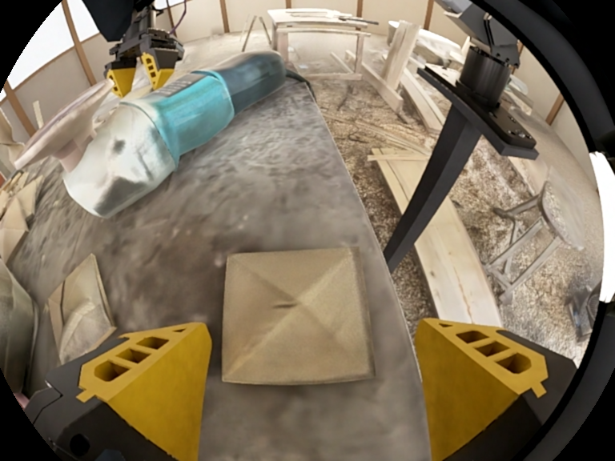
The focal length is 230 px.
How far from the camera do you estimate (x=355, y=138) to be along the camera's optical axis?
1.481 meters

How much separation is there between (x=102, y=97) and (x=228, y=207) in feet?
0.357

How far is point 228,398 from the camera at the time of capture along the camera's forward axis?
8.5 cm

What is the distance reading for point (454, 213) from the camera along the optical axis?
104.2 cm

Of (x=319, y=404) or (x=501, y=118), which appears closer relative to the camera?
(x=319, y=404)

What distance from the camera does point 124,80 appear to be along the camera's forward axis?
0.240 metres

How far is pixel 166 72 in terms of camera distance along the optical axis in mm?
236

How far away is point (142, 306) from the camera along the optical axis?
108 millimetres

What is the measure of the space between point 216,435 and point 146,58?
0.403 m

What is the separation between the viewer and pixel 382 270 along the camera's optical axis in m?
0.120

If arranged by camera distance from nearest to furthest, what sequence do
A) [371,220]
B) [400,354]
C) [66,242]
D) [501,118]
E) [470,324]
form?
[470,324] < [400,354] < [66,242] < [501,118] < [371,220]

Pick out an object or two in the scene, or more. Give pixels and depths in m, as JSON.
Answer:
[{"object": "teal angle grinder", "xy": [197, 111], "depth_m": 0.147}]

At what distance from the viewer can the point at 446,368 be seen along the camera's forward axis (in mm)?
60

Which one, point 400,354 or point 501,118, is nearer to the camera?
point 400,354

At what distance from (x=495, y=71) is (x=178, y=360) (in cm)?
35.6

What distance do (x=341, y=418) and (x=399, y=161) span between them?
1.379 meters

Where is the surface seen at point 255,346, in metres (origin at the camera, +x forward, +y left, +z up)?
(0.093, 0.023, -0.052)

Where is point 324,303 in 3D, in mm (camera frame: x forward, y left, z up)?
(101, -8, -33)
